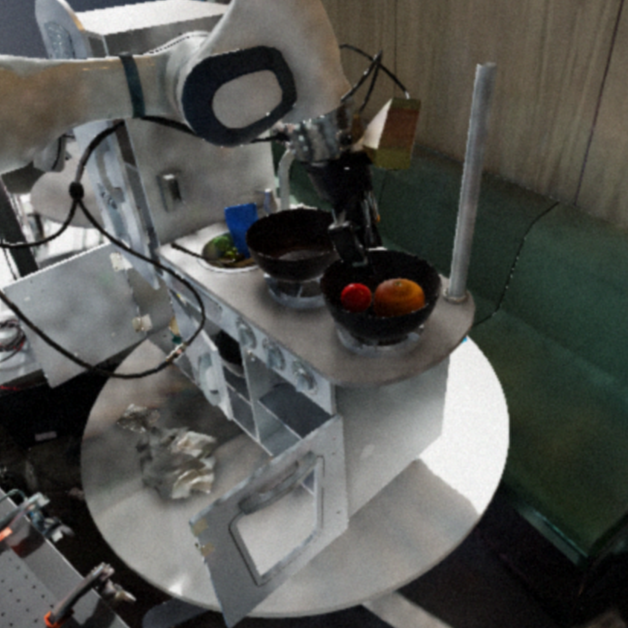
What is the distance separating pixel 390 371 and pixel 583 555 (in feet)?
3.293

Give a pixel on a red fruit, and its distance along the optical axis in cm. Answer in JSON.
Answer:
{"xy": [358, 302], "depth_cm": 79.0}

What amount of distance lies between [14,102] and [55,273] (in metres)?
0.816

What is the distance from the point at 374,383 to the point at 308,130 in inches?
13.63

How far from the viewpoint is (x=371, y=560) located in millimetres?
1010

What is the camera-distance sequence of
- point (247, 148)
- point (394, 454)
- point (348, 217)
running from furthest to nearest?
point (247, 148) → point (394, 454) → point (348, 217)

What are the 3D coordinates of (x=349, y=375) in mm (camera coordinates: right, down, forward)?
(50, 85, 754)

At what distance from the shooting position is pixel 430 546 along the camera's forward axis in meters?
1.021

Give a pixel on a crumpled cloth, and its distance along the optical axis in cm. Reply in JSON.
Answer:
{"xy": [157, 451], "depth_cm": 116.9}

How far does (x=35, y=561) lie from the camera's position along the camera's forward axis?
0.947 meters

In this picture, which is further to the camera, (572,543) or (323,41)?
(572,543)

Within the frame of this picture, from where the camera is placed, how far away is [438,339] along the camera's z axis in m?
0.801

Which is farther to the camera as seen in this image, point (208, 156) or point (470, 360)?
point (470, 360)

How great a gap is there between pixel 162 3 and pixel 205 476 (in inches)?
37.70

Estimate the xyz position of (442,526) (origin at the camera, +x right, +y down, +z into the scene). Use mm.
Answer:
(248, 408, 1050)

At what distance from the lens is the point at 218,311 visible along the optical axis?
0.966m

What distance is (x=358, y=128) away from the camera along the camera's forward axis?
0.597 metres

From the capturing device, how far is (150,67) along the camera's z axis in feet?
1.941

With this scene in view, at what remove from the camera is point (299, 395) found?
105.3cm
